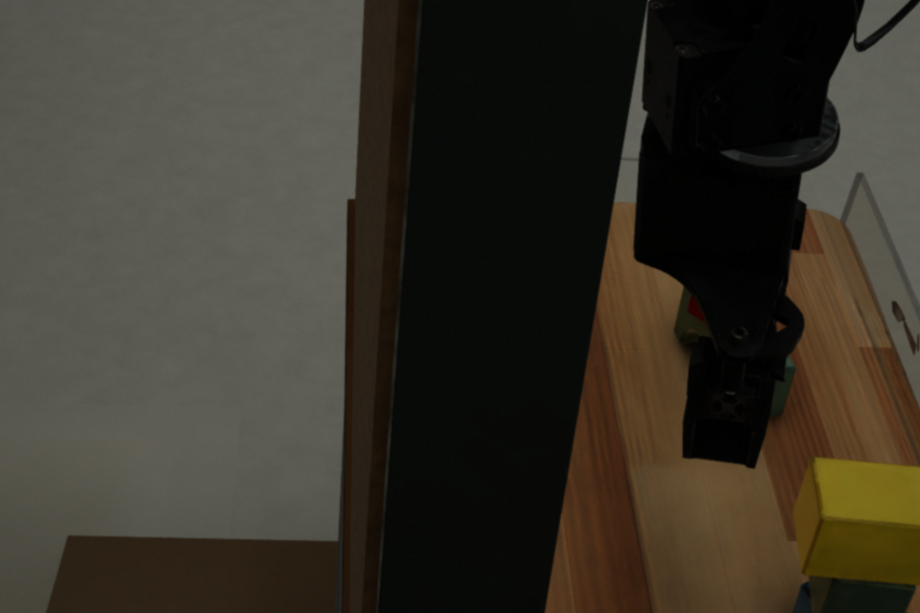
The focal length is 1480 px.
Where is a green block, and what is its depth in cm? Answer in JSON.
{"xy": [839, 603], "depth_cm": 50.2}
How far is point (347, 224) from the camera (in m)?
0.706
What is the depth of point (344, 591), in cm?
53.7
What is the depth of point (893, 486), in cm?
49.0
